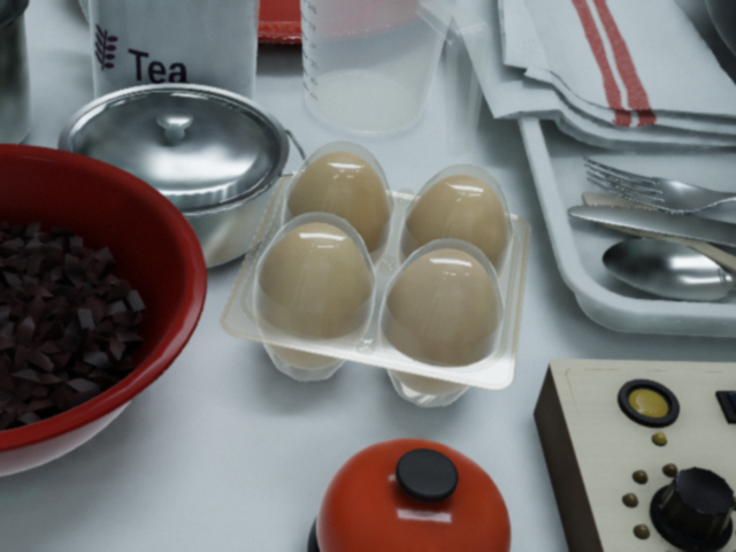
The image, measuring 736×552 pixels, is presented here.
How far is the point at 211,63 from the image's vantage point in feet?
1.69

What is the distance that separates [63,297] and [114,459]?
62 millimetres

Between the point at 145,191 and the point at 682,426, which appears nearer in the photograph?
the point at 682,426

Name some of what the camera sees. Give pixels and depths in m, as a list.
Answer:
- clear plastic cup (381, 78): 0.537 m
- spoon (679, 269): 0.499 m
- fork (682, 199): 0.543 m
- knife (705, 229): 0.516 m

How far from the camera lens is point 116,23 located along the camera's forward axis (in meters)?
0.50

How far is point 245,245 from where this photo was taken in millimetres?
474

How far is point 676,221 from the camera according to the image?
51.8 cm

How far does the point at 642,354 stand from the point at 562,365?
0.07 meters

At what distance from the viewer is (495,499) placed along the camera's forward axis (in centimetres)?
34.9

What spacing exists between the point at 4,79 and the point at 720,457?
34.3cm

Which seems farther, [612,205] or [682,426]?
[612,205]

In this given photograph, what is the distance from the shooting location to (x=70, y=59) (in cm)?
59.2

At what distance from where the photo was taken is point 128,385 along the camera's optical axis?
1.127 ft

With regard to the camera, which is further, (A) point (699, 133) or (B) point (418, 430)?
(A) point (699, 133)

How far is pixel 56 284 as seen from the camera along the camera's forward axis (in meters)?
0.41

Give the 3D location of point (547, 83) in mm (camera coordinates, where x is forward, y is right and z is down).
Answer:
(559, 92, -99)

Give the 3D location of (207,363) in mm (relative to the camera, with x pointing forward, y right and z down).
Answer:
(430, -63, 35)

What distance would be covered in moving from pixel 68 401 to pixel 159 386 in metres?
0.06
